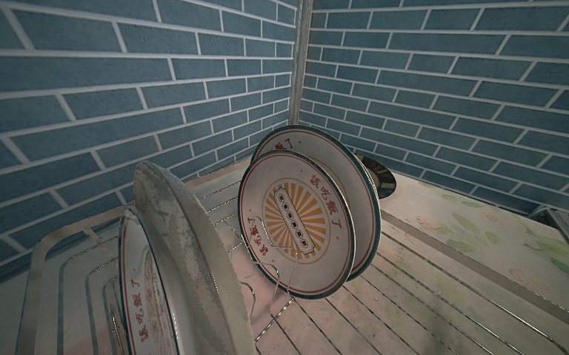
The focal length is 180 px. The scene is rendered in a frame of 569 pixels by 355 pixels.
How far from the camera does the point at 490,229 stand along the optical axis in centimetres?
37.3

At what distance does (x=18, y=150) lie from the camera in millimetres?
226

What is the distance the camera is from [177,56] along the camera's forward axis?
1.069 feet

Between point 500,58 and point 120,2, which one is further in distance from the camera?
point 500,58

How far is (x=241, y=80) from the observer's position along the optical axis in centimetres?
46.4

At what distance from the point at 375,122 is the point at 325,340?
1.861ft

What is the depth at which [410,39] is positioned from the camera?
17.40 inches

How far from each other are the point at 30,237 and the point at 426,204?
0.726 metres

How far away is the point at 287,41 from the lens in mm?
550

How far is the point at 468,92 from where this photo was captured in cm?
42.6

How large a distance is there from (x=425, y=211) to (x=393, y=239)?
0.243 m

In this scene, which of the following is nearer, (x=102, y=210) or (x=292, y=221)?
(x=292, y=221)

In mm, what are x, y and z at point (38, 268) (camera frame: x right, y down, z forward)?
(-214, 79, 157)

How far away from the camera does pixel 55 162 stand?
0.254 metres

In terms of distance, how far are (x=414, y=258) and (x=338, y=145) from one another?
27.6cm

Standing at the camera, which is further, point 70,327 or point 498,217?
point 498,217

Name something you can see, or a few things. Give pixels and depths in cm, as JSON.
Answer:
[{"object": "white plate", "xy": [155, 297], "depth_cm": 15.5}, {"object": "metal wire dish rack", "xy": [35, 287], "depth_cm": 14.4}]

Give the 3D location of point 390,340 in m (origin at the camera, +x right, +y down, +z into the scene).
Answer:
(0.126, 0.195, 0.215)
